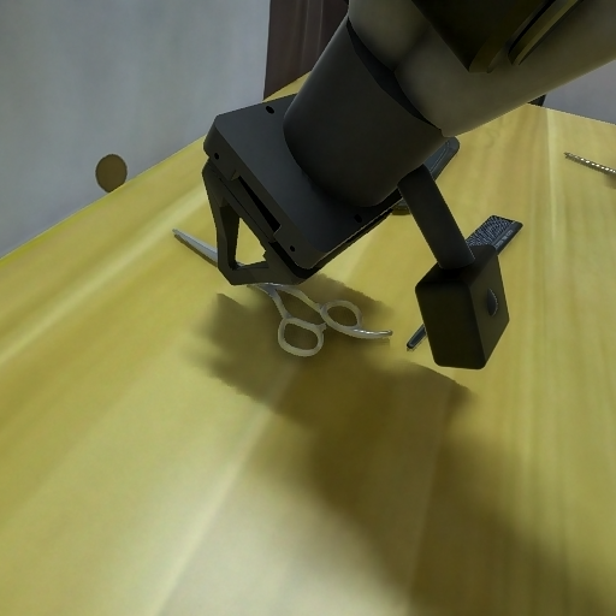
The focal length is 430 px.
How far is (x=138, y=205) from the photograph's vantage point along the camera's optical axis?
12.73 inches

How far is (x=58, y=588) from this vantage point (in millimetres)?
146

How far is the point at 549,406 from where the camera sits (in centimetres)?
23.0

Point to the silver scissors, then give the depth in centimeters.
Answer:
[330,323], 24.8 centimeters

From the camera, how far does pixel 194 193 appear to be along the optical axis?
1.134 ft

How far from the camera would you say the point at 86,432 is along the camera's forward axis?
0.617 ft

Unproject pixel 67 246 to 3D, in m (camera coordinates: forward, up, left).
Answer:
(0.278, 0.040, 0.157)

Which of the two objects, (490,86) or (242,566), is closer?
(490,86)

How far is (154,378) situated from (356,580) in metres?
0.128

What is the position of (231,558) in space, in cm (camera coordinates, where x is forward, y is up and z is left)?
(15.9, -9.4, 2.9)

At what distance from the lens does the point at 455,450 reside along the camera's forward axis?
204 mm

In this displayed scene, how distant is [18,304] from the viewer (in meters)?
0.237

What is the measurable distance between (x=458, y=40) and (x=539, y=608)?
0.192 m

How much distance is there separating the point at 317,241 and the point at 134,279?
0.153 m

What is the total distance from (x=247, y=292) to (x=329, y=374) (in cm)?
7.7

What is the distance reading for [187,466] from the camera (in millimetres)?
183

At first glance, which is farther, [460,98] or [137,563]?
[137,563]

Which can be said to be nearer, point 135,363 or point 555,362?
point 135,363
